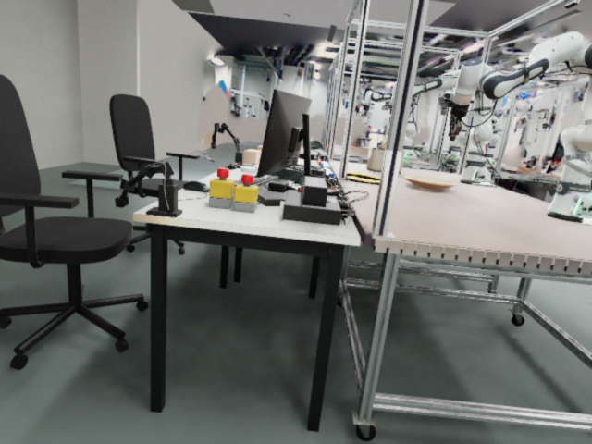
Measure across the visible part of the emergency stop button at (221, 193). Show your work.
Real size ~ 13.6 cm
Edge pixels: (220, 208), (223, 168)
Size in the image = sqrt((223 - 220)**2 + (208 - 168)**2) = 40 px
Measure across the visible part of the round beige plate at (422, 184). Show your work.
Real size ~ 25.6 cm
Edge pixels: (407, 180), (453, 186)
Size in the image = sqrt((453 - 407)**2 + (186 - 180)**2) = 46 px
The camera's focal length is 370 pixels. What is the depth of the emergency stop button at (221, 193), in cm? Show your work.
Distance = focal length * real size / size in the image = 370 * 13.6 / 40 = 125.8 cm
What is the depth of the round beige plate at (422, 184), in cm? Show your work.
Distance = focal length * real size / size in the image = 370 * 25.6 / 46 = 205.9 cm
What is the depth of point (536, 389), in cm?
167.5
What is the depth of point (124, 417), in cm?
129.4
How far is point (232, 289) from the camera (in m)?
2.34
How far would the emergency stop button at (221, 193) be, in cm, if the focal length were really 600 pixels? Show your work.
Distance = focal length * real size / size in the image = 600 * 13.6 / 40 = 204.0 cm
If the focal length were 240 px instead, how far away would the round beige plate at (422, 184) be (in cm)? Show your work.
Distance = focal length * real size / size in the image = 240 * 25.6 / 46 = 133.6 cm
